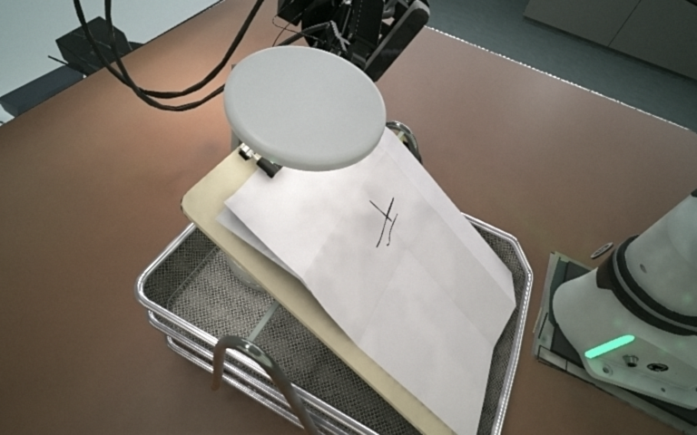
**Question:** how far away is the white desk lamp at 339,128 from point 320,290
**Answer:** Approximately 115 mm

**Question:** how far away is point 275,246 from point 484,419
**Answer:** Approximately 269 mm

**Question:** how far away is point 115,29 from point 237,146
**Answer:** Approximately 1032 mm

**Question:** how far away is point 149,109 from point 671,392
**Answer:** Approximately 945 mm

**Question:** Which of these two is further from the camera: point 149,109, the white desk lamp at 339,128?
**Answer:** Point 149,109

**Question:** Compute the depth of point 320,290 in camera coordinates.
**Answer:** Approximately 292 mm

**Question:** If I'm looking through this camera, how far away is point 484,419?
**Answer:** Approximately 386 mm

